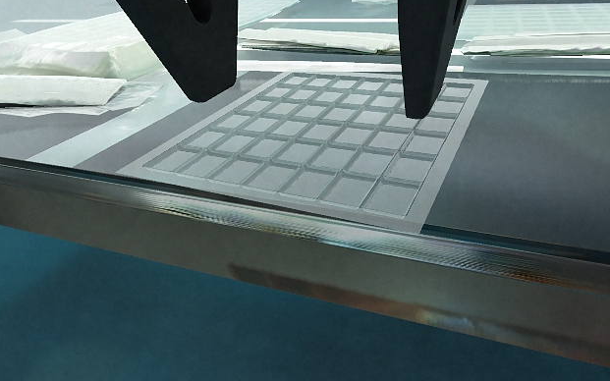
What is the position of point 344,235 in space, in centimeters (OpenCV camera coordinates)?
(2.6, 3.0, 29.0)

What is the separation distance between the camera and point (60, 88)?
0.528 metres

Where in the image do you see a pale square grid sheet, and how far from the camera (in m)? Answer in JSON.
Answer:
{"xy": [261, 7], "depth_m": 0.966}

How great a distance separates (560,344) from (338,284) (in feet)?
0.506

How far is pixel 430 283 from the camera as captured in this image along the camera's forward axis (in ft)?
0.971

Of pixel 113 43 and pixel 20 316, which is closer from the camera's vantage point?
pixel 113 43

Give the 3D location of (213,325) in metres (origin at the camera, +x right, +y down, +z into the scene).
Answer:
(-0.251, 0.374, 1.224)

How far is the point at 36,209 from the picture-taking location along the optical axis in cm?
45.1

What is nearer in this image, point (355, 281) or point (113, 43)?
point (355, 281)

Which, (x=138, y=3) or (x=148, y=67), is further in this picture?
(x=148, y=67)

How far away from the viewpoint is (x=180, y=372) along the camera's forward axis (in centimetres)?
110.3

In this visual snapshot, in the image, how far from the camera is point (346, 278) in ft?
1.071

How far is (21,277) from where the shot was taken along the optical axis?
149.7 cm

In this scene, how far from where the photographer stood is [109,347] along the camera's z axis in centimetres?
119.9

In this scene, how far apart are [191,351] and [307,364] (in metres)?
0.313

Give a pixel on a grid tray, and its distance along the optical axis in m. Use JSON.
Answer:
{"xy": [328, 147], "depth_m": 0.356}

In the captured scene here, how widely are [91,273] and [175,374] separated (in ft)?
1.848

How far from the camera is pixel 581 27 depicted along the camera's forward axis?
23.87 inches

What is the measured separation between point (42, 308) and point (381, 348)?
1.011 metres
